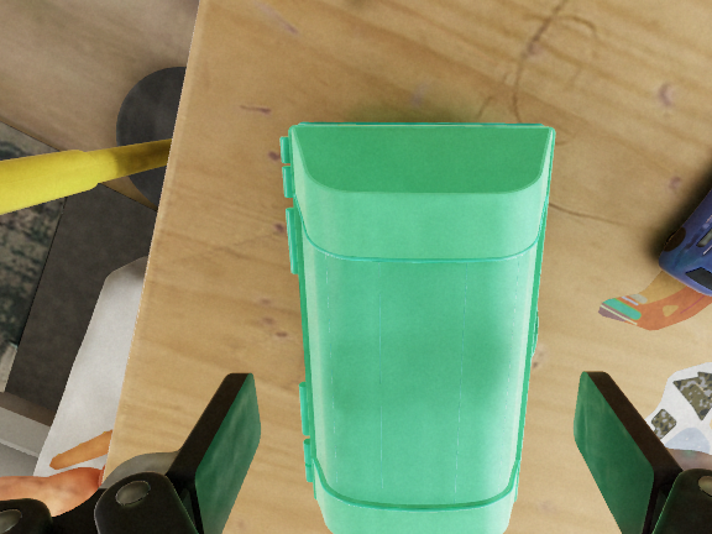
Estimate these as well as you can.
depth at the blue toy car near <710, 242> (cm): 18.1
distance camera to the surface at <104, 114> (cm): 114.8
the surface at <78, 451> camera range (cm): 79.8
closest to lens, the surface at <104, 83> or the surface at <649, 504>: surface at <649, 504>
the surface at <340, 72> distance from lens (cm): 19.6
